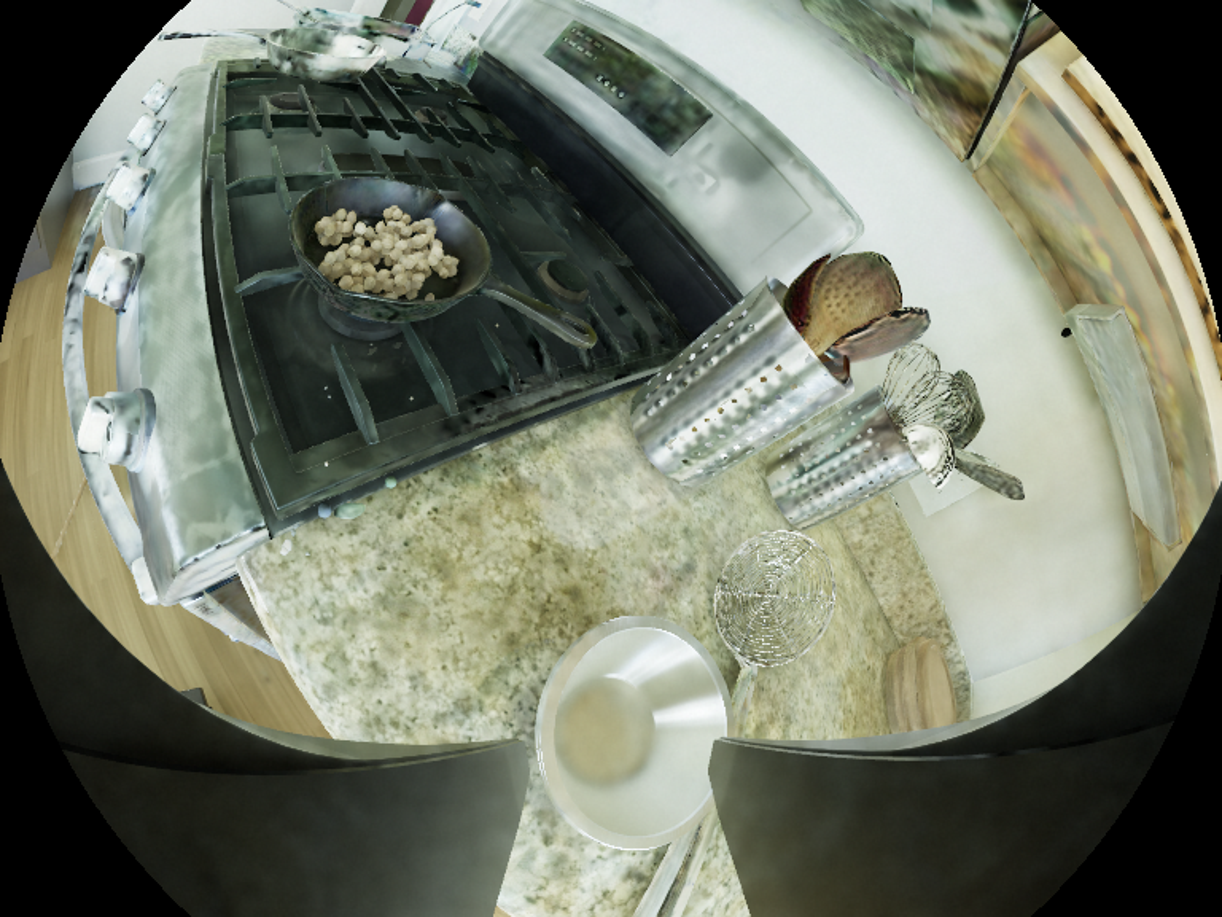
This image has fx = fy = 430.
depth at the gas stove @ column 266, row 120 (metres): 0.241
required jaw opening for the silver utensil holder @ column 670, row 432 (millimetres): 110
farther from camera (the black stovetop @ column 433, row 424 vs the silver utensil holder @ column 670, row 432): silver utensil holder
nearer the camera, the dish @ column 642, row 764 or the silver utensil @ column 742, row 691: dish
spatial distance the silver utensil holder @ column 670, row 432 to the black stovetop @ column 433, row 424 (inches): 7.9
